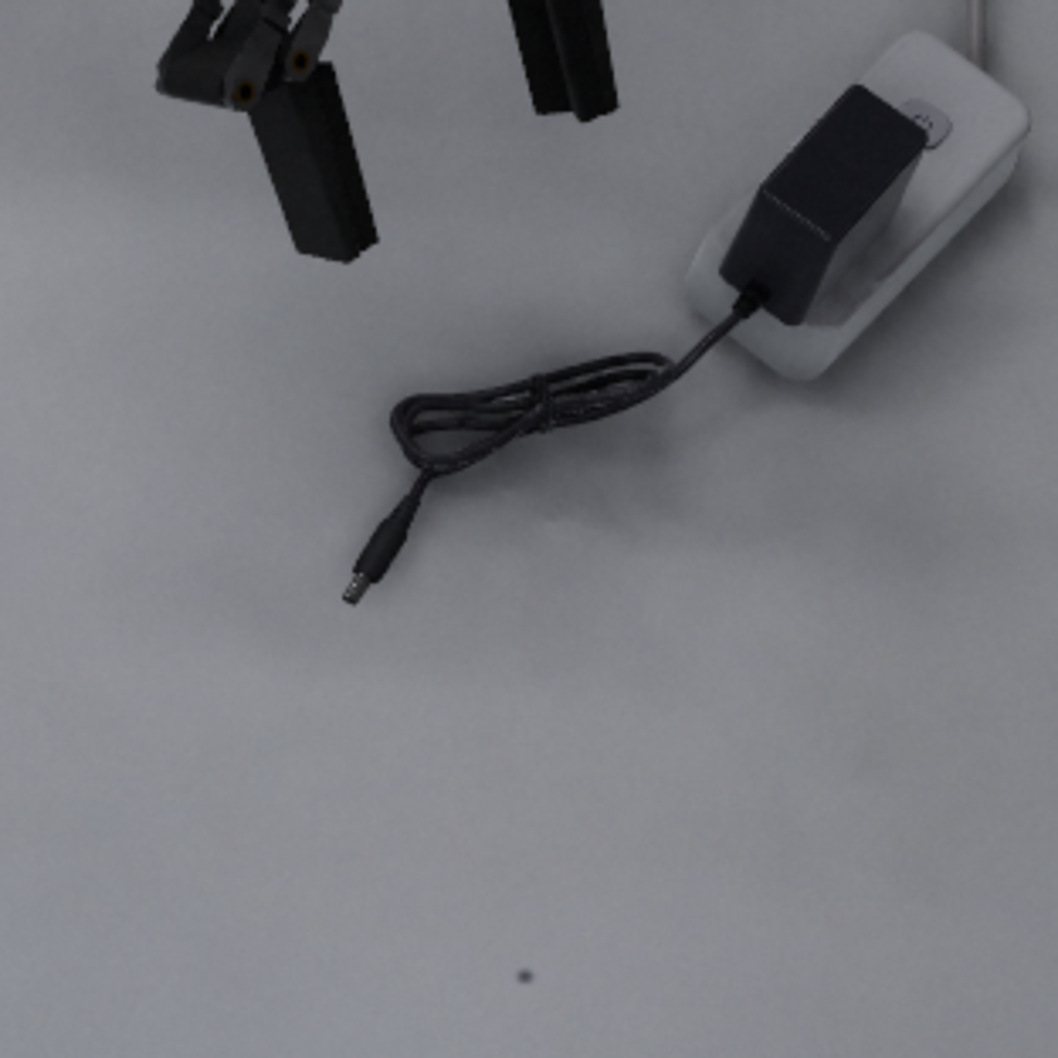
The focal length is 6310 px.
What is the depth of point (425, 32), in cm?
196.9
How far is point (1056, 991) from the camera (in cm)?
183.1
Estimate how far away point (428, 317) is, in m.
1.916
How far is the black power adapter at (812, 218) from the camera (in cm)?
187.3
